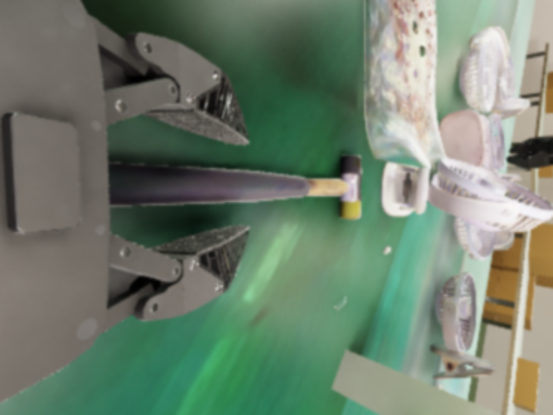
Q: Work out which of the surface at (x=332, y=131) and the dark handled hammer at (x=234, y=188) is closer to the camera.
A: the dark handled hammer at (x=234, y=188)
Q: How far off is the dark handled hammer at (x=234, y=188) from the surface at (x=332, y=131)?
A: 5.5 inches
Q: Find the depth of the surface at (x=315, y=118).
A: 10.7 inches
